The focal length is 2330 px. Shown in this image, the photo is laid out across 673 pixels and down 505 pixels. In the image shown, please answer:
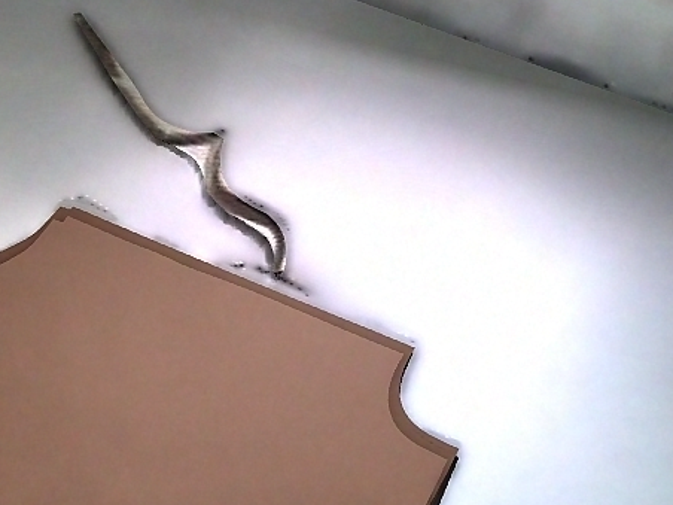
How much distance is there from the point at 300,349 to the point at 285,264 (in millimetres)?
106

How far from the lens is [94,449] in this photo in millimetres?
2255

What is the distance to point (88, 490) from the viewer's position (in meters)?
2.226

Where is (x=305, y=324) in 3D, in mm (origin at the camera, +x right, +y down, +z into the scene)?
(-31, 73, 2365)

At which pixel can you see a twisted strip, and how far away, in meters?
[210, 145], 2.501 meters

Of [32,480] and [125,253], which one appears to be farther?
[125,253]

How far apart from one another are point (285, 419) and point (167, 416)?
116 millimetres

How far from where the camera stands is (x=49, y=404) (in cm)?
228.2

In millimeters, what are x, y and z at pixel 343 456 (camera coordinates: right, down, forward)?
(7, 199, 2271)

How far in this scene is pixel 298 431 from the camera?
228.5 centimetres

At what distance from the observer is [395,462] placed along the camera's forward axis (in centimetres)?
227.2

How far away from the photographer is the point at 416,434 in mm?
2297

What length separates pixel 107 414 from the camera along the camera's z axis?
7.481ft

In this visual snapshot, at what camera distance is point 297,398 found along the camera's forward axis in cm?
230.9

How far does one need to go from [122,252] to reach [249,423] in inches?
9.64

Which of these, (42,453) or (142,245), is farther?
(142,245)

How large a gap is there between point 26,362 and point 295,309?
0.916 ft
